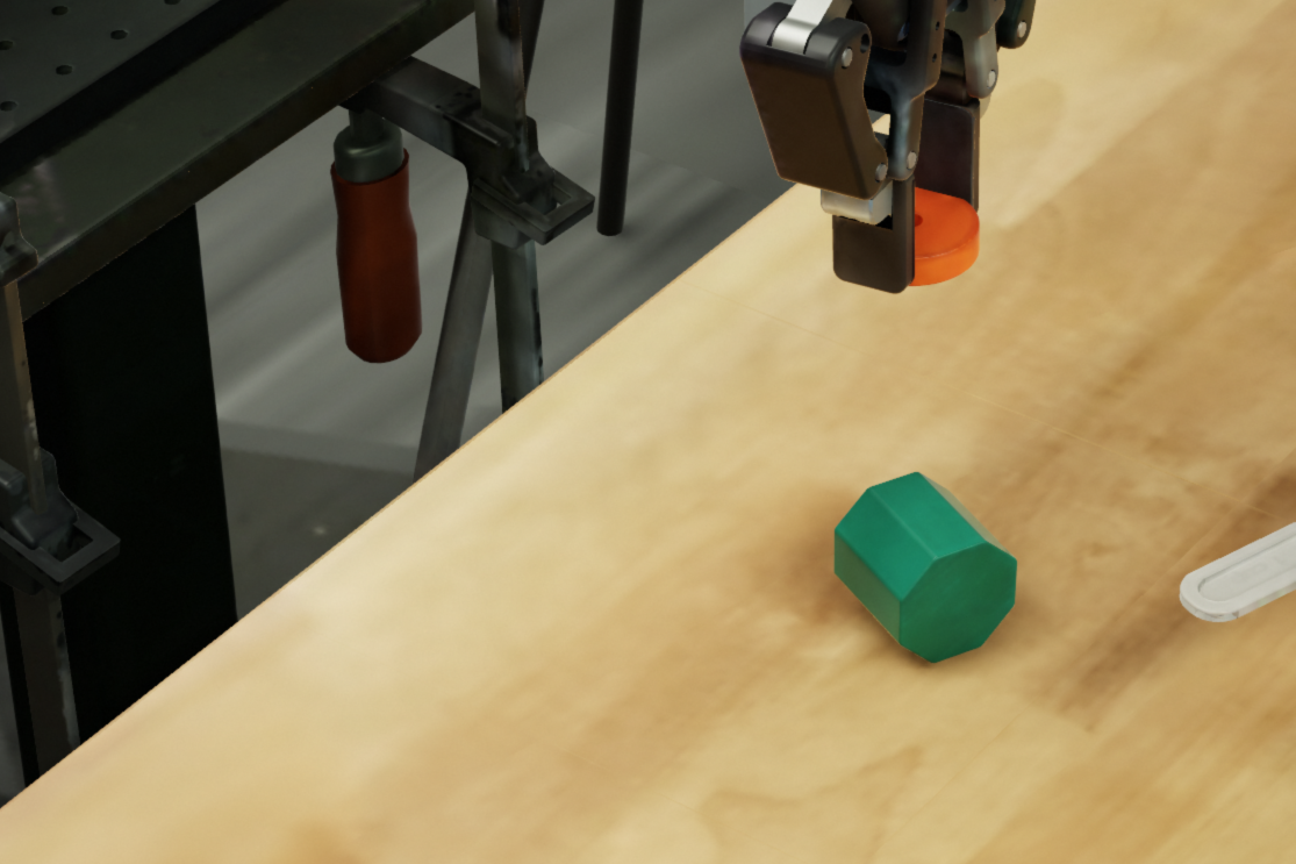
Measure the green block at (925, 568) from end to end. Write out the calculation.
Physical size ≈ 5.3 cm
Opposite edges: (857, 501), (991, 634)
Apparent size = √((991 - 857)² + (634 - 501)²) = 189 px
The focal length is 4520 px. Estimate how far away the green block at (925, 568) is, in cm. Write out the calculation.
Distance = focal length × physical size / apparent size = 4520 × 5.3 / 189 = 126.8 cm
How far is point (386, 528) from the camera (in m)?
1.316
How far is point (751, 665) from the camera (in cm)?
126.0
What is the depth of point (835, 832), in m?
1.202
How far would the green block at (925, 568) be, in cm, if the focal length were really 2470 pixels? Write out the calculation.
Distance = focal length × physical size / apparent size = 2470 × 5.3 / 189 = 69.3 cm
